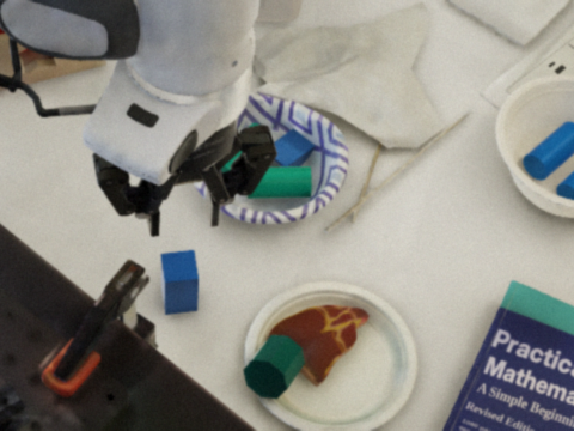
- how far is it the green block at (286, 352) to the point at (542, 189)
Answer in mm. Tell me briefly.
- Roughly 283 millimeters.
- Distance from camera: which is greater, the green block at (286, 352) or the crumpled grey sheet at (341, 67)? Tell me briefly.
- The crumpled grey sheet, I'd say.
- Let me know the depth of the point at (560, 370). Answer in mm. Tell me briefly.
- It's roughly 1057 millimeters from the lens.
- Give me the range from the camera to the point at (66, 111). Answer in mm. Tell me briefly.
- Estimated at 868 millimeters.
- Give the depth of the point at (542, 189) relative to the camera. Answer in mm. Tell me briefly.
- That's 1135 millimeters.
- Tell me the distance from the camera to the point at (517, 92). Answer in mm. Tell me briefly.
- It's roughly 1193 millimeters from the lens.
